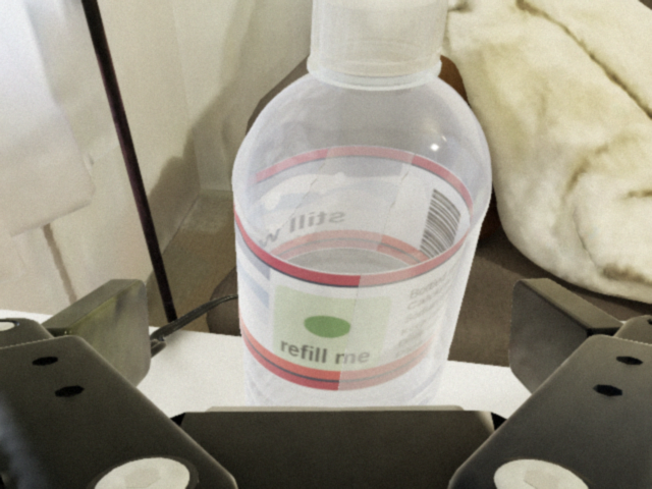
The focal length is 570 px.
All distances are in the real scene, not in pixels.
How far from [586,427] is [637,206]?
0.794m

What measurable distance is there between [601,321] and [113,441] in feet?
0.260

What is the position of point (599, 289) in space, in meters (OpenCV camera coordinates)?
(0.373, 0.062, 0.775)

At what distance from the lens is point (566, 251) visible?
2.541 ft

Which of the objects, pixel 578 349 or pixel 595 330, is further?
pixel 595 330

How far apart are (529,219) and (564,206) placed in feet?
0.160

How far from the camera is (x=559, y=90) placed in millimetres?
782

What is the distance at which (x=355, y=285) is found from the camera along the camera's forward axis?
12.1 cm

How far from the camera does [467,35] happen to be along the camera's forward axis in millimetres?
860

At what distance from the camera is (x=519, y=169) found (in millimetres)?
780

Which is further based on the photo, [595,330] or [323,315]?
[323,315]

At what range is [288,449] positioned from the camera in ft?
0.174

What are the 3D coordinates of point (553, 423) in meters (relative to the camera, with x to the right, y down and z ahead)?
(0.018, 0.014, 0.045)

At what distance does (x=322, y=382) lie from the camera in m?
0.140

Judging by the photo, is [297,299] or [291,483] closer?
[291,483]

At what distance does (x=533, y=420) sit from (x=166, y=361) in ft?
0.839

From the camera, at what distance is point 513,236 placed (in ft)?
2.679
